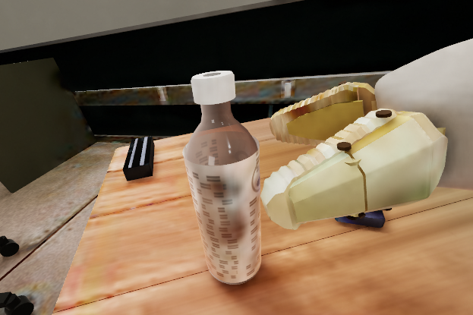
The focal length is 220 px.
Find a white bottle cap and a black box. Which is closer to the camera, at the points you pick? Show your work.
White bottle cap: pixel (213, 85), depth ~ 14.9 cm
Black box: pixel (135, 164), depth ~ 46.5 cm
Compare the depths: 14.9 < 46.5
Closer: white bottle cap
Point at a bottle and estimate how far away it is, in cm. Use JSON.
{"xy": [224, 178], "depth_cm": 16.8}
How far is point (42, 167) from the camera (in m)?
1.56
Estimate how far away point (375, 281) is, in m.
0.23
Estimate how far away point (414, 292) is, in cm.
22.0
